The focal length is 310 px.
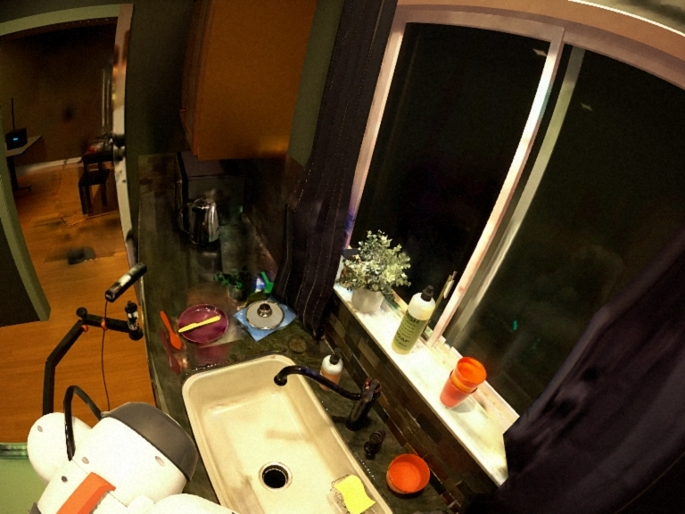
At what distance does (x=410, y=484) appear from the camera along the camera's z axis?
2.325 feet

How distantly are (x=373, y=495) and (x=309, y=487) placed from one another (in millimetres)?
250

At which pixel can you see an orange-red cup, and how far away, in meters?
(467,378), 0.675 meters

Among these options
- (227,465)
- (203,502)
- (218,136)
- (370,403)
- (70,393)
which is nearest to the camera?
(203,502)

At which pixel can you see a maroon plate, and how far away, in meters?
(202, 313), 1.103 meters

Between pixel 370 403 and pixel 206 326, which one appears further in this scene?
pixel 206 326

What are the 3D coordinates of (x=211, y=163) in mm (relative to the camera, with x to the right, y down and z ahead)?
(-725, -517, 1581)

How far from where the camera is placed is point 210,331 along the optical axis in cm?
104.4

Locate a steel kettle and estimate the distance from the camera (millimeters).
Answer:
(203, 227), 1401 millimeters

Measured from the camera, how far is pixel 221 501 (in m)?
0.602

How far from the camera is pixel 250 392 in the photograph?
107.7 cm

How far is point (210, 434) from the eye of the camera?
2.967ft

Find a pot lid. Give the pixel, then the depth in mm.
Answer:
(274, 312), 1168 mm

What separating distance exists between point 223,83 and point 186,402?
3.507 feet

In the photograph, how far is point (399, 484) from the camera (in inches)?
27.70

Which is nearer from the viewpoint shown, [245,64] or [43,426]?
[43,426]

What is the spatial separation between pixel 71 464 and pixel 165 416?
108 millimetres

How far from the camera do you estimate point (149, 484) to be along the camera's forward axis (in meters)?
0.176

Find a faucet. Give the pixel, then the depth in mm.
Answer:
(356,415), 809 mm

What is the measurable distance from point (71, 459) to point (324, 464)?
0.944m

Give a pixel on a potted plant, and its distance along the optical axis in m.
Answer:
(366,301), 0.881 m

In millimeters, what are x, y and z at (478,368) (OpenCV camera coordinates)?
(318, 260, 653)

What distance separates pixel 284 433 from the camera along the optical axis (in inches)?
39.42
